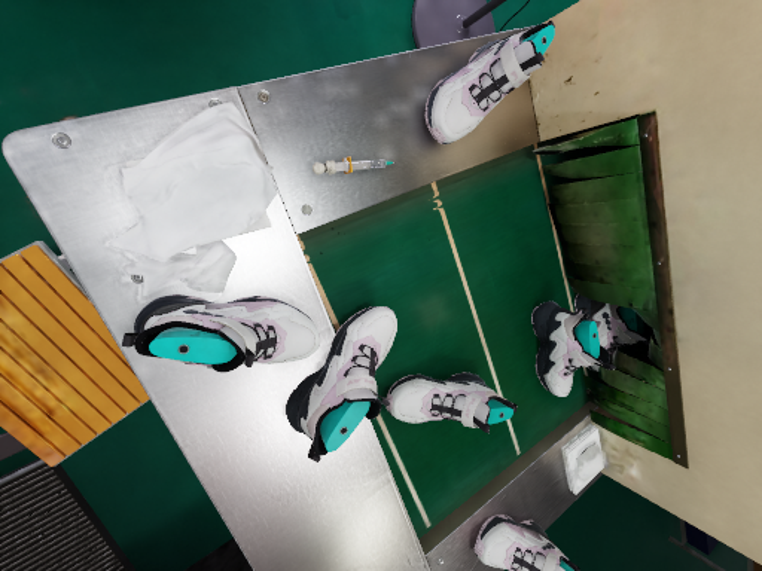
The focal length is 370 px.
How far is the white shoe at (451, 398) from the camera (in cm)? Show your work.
Actual size ≈ 28.0 cm
Endpoints: (388, 391), (517, 407)
Size in pixels = √((517 - 388)² + (407 - 391)²) = 130 px
Distance from the camera = focal length × actual size / size in pixels = 370 × 28.0 / 130 = 79.7 cm
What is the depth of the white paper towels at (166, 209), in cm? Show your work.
Actual size ≈ 25.2 cm
Endpoints: (113, 246), (260, 145)
Size in pixels = √((260 - 113)² + (246 - 145)²) = 178 px
Distance from the camera = focal length × actual size / size in pixels = 370 × 25.2 / 178 = 52.4 cm
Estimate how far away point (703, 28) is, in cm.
55.0
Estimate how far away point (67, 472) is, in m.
1.168
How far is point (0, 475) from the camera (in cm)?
109.4
